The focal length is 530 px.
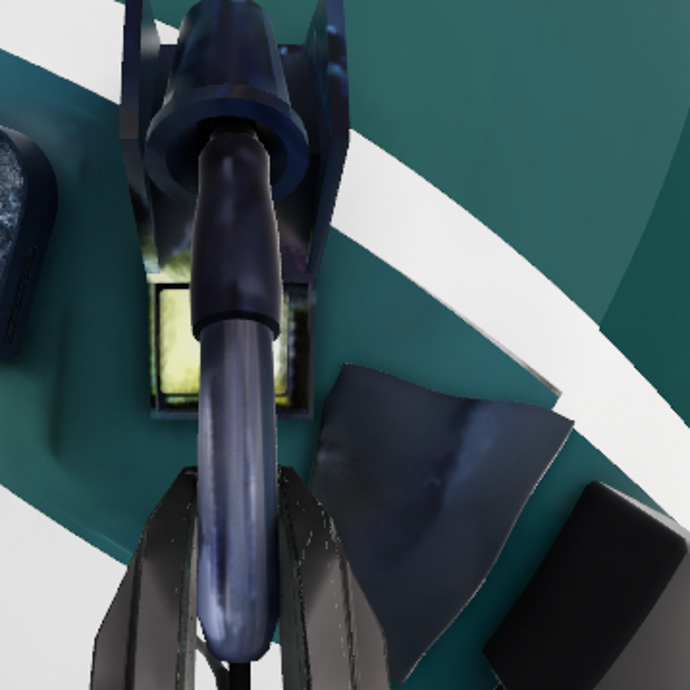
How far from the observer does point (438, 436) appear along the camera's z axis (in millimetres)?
262

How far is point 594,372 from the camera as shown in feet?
0.96

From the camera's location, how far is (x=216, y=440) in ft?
0.32

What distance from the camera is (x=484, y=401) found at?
27.5cm

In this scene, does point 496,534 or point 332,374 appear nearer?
point 332,374

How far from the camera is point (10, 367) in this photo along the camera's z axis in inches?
8.75

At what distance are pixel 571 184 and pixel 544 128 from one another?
1.35 inches

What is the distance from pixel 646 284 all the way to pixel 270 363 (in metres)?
0.28

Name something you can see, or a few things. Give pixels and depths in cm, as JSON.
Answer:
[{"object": "soldering iron stand", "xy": [191, 72], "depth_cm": 12.8}, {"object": "soldering station", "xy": [635, 592], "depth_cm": 22.7}]

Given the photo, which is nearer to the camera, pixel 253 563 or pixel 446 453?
pixel 253 563

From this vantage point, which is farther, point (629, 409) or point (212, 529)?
point (629, 409)

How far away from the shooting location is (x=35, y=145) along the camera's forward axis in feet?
0.68

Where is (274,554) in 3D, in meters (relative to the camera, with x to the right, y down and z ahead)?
(-0.012, 0.039, 0.092)

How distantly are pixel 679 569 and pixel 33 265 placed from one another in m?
0.35

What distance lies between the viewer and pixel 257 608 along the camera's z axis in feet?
0.28

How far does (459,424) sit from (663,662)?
0.634 ft

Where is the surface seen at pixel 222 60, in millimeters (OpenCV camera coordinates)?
(-30, -79, 129)

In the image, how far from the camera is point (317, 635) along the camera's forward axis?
7.3 cm
